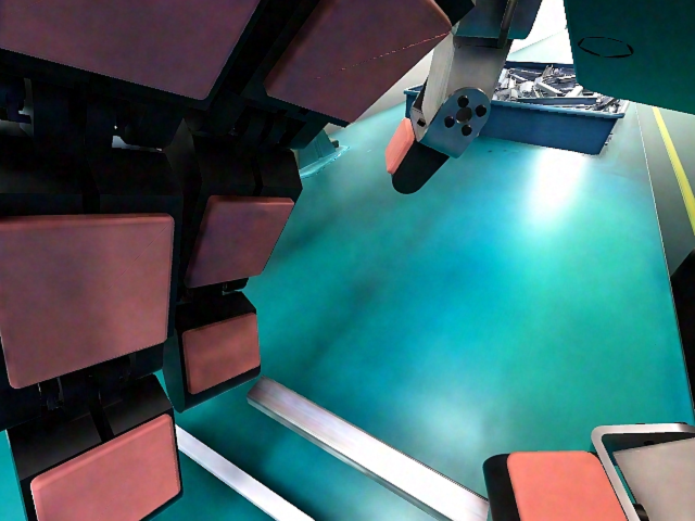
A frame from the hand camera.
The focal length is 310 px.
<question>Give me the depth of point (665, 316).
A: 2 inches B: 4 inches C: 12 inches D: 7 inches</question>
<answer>D</answer>
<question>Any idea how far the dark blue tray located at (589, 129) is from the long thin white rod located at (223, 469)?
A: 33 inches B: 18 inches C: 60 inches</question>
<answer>B</answer>
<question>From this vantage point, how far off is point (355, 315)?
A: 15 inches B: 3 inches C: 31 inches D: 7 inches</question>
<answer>D</answer>
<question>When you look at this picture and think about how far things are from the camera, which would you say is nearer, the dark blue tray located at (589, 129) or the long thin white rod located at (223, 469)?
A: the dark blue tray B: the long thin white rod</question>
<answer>B</answer>
